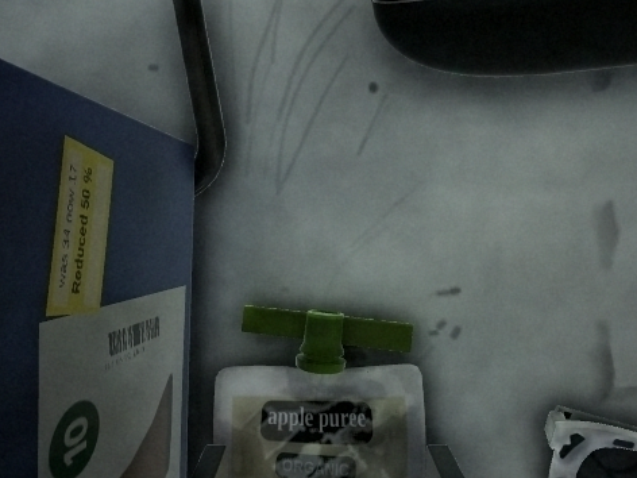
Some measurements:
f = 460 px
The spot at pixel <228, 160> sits 196 mm from the camera.
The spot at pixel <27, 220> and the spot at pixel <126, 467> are 83 mm apart.
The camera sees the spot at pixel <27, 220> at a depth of 98 mm.
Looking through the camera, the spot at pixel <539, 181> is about 175 mm away.
